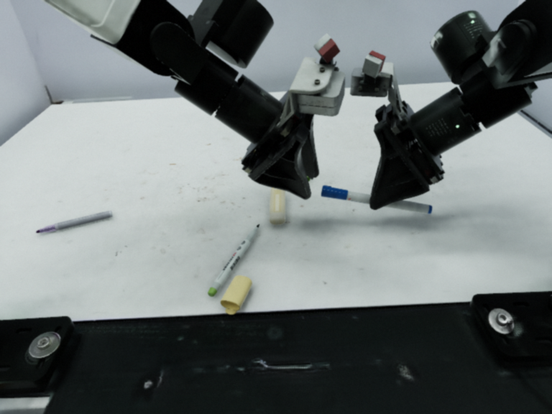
1. What's the difference between how far the highlighter pen located at (275, 192) is and how far the yellow pen cap located at (232, 300) is from the camera? (Unit: centimeters)
around 17.0 cm
2. Work out which of the white pen located at (217, 285) and the surface at (47, 364) is closer to the camera.
the surface at (47, 364)
3. Distance, the highlighter pen located at (275, 192) to the surface at (235, 411)? (Unit: centimeters)
around 32.3 cm
4. please estimate depth for the grey pen located at (49, 228)
(Unit: centimeters)
around 55.0 cm
5. If I'm looking through this camera, how far away is the surface at (224, 379)? (Unit: centimeters)
around 35.8 cm
6. The blue pen cap located at (328, 192) or the surface at (8, 344), which one's closer?
the surface at (8, 344)
